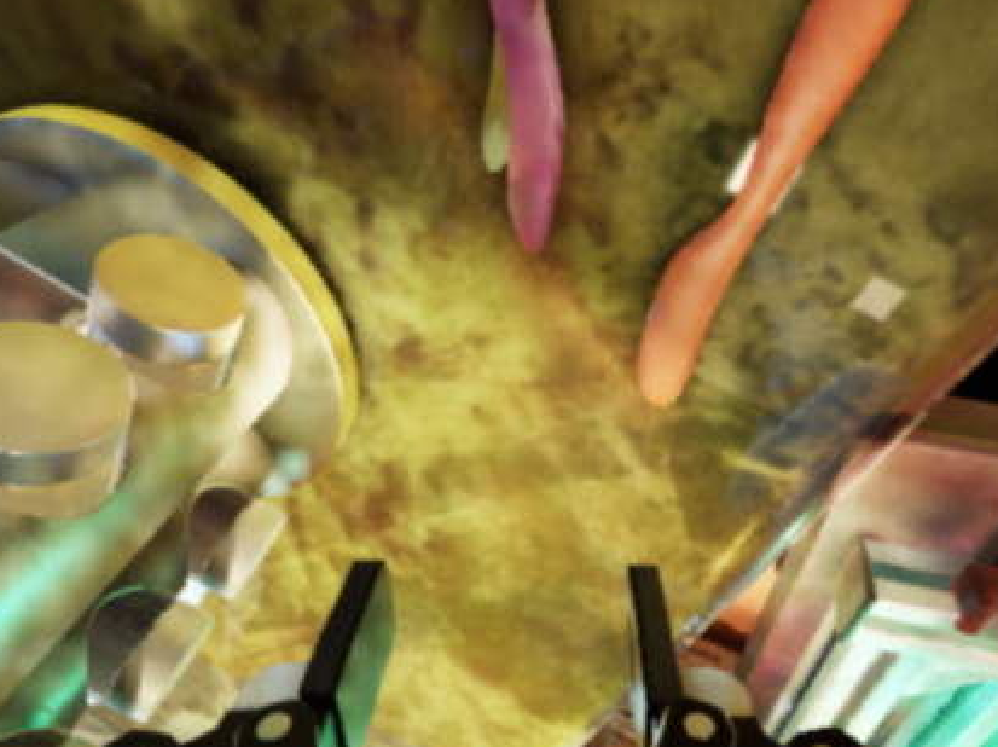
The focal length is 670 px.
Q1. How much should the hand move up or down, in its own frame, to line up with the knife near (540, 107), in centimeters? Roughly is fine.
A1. 9 cm up

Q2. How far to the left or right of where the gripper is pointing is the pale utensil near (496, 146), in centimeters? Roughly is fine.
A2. 1 cm left

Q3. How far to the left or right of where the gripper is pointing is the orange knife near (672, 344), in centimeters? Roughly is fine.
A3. 5 cm right

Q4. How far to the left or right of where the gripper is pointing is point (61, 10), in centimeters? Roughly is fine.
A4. 16 cm left

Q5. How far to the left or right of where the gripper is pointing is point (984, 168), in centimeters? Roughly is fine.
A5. 14 cm right

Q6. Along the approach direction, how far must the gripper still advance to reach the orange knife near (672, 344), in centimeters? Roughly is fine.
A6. approximately 13 cm

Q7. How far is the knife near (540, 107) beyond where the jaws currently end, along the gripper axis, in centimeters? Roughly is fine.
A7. approximately 12 cm

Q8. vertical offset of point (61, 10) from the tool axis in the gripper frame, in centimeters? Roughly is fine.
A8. 12 cm up

